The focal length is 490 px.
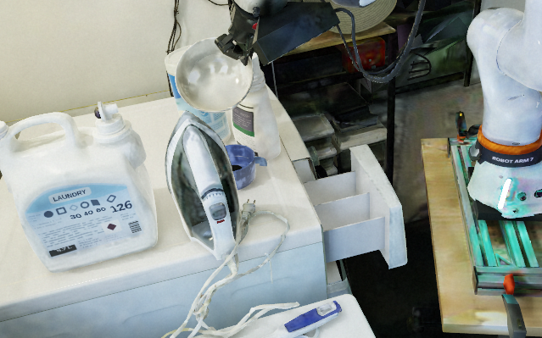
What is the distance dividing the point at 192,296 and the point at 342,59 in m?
1.28

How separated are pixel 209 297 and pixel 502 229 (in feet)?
2.13

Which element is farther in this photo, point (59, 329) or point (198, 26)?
point (198, 26)

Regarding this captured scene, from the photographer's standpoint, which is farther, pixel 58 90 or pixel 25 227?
pixel 58 90

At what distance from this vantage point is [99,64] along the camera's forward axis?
143.3 cm

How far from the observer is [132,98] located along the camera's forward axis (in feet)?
4.93

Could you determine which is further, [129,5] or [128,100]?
[128,100]

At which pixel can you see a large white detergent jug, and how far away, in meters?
(67,212), 0.802 meters

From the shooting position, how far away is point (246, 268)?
900mm

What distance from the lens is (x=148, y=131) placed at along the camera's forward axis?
4.143ft

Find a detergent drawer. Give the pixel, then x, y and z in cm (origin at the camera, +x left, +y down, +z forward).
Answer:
(364,196), at (-19.3, 5.8, 101.3)

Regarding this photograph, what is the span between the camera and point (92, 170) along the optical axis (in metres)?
0.79

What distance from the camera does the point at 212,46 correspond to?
0.91 m

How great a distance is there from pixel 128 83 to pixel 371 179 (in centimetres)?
84.4

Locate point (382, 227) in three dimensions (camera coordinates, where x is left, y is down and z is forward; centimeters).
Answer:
(-21.9, 11.5, 95.9)

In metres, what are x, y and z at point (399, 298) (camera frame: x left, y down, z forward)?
(-0.523, 0.530, 1.993)

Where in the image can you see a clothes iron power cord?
[287,230]

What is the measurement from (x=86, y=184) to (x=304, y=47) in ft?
3.91

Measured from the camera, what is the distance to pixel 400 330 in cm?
186.7

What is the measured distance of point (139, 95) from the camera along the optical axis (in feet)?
4.94
